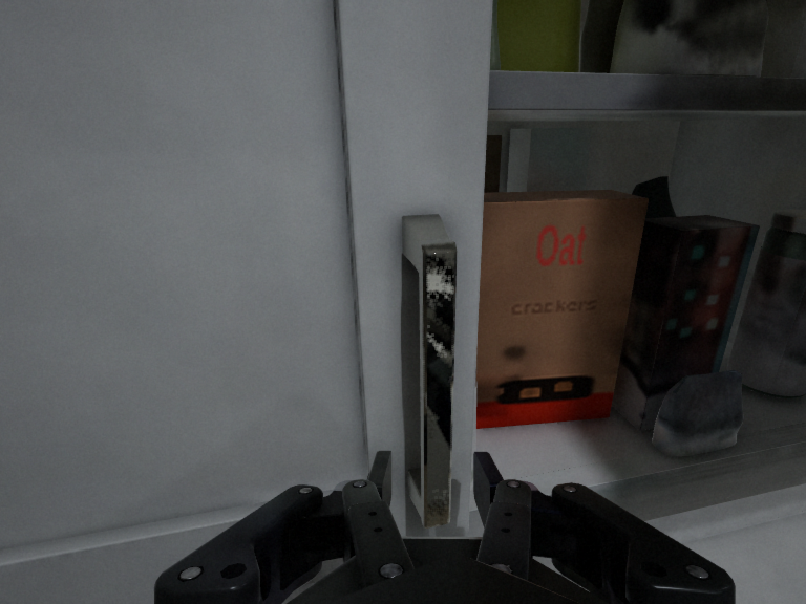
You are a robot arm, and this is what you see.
In the wrist camera's image, what's the vertical gap between the surface at [757, 316] and the gripper's pointing direction? Reply in plain English.
Offset is 6.7 centimeters up.
Relative to the gripper, is the surface at [599, 9] on the left?
No
What planar nudge makes the fingers point straight at the surface at [790, 213]? Reply in plain English.
Slide 31.1 centimeters right and 15.5 centimeters up.
The surface at [757, 316] sideways from the fingers: how far? Reply in plain English.
29.8 centimeters right to line up with the surface at [757, 316].
If we only count the gripper's forward direction, how far is the surface at [790, 213] from the fingertips? Reply in plain English.
Around 16.7 centimeters to go.
